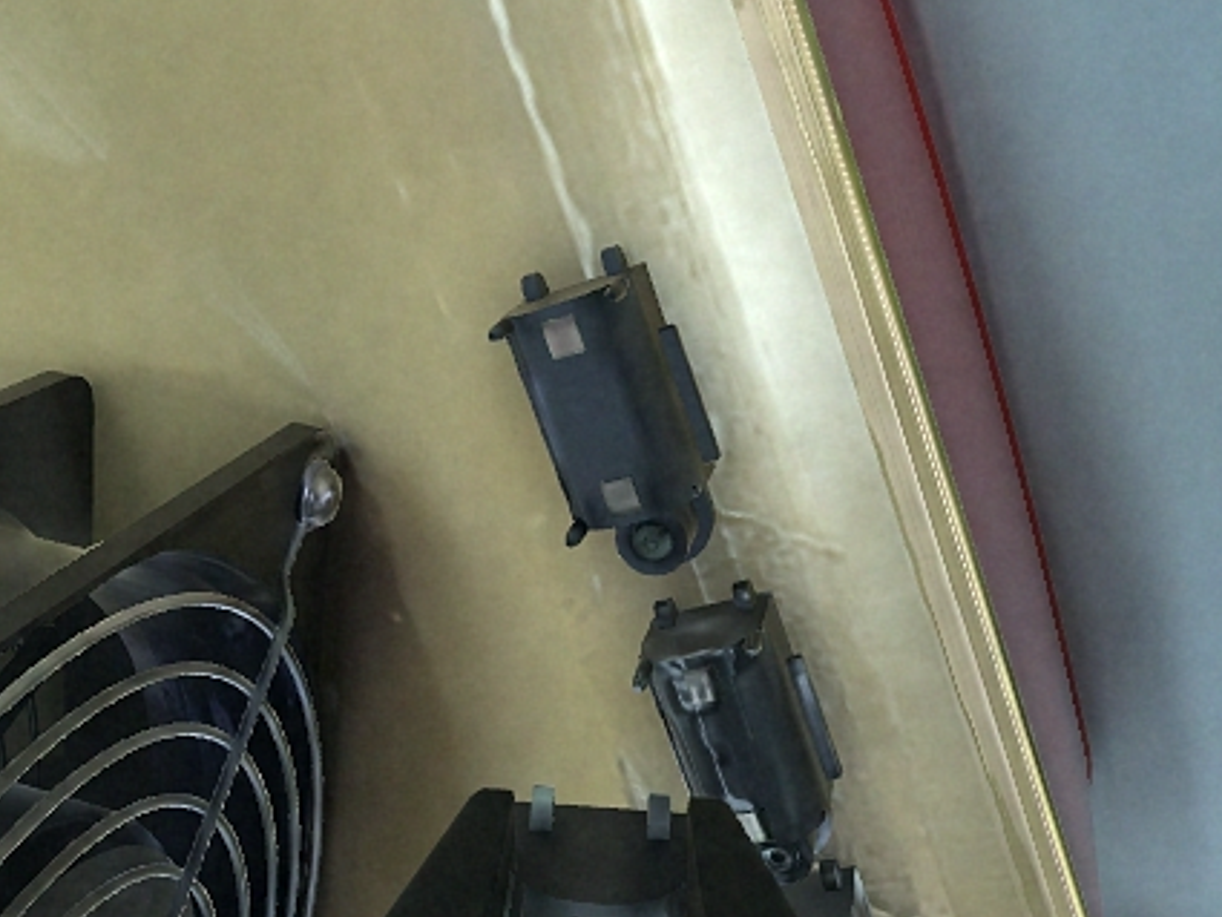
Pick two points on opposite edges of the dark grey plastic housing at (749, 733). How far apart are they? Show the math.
True span ≈ 3.3 cm
Edges: (687, 609), (813, 862)
Span in pixels = √((813 - 687)² + (862 - 609)²) = 283 px
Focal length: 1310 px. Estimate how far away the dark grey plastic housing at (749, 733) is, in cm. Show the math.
Distance = focal length · true span / span in pixels = 1310 · 3.3 / 283 = 15.3 cm
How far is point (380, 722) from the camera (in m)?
0.17
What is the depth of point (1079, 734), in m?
0.21
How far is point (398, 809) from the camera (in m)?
0.18
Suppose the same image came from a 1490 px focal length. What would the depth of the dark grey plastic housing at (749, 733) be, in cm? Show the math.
Distance = focal length · true span / span in pixels = 1490 · 3.3 / 283 = 17.4 cm
